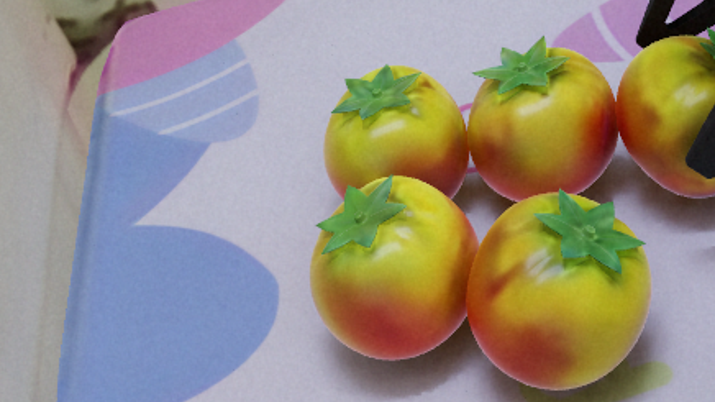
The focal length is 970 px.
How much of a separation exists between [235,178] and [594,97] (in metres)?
0.198

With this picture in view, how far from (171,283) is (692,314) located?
0.239 m

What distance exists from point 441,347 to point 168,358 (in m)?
0.120

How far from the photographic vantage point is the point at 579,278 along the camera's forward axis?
327mm

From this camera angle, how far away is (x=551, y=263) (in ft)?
1.087

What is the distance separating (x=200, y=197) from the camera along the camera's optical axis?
20.21 inches

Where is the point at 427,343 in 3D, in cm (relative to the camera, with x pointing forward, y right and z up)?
(37.0, 2.7, -5.5)

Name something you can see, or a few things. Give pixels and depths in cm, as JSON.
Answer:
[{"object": "red yellow tomato", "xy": [582, 315], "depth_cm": 32.5}]

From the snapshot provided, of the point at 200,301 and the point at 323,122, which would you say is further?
the point at 323,122

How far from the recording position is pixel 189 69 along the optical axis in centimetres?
62.2

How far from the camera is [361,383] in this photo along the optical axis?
15.36 inches

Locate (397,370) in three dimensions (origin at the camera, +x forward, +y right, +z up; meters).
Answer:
(0.391, 0.017, -0.069)

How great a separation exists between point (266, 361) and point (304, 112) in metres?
0.186

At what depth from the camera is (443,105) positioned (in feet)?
1.444

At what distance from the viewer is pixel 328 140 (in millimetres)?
448

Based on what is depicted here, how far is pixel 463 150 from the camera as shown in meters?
0.443
